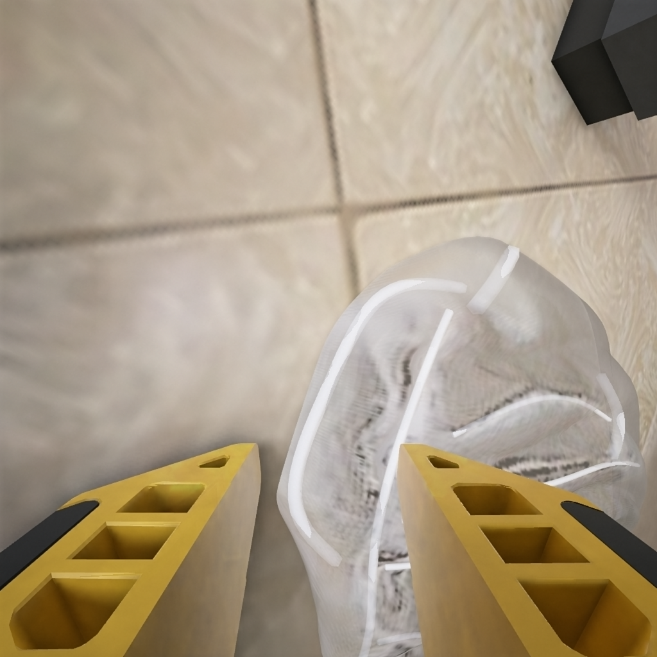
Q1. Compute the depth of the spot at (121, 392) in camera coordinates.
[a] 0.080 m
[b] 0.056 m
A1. a

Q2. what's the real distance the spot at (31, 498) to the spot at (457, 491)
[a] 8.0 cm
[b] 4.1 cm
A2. a

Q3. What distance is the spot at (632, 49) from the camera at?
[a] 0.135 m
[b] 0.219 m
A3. a

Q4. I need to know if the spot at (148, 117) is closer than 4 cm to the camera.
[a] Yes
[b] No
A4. b

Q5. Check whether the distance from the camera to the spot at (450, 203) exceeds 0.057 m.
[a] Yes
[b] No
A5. a

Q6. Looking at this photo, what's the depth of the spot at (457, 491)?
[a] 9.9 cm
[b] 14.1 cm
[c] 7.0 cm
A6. c

